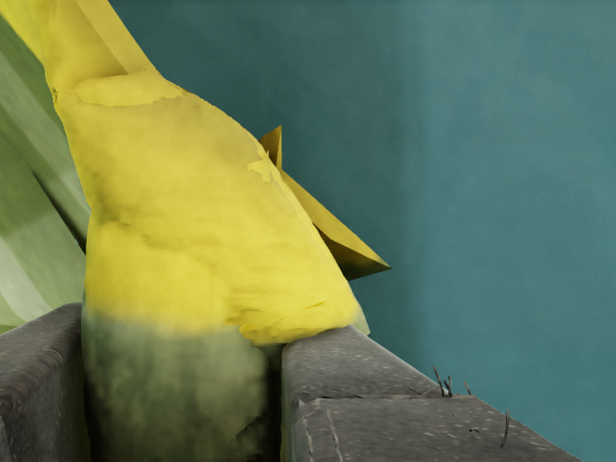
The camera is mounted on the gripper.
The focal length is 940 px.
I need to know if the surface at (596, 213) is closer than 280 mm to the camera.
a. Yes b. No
a.

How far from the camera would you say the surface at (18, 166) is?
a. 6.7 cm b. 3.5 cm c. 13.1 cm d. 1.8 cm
c.

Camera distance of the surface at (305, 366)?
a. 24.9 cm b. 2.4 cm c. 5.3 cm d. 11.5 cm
c.

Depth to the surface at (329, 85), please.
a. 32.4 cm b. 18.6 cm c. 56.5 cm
b.

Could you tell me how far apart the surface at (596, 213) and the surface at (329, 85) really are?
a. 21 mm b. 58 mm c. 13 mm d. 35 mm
b.

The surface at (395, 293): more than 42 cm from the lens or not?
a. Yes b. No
b.

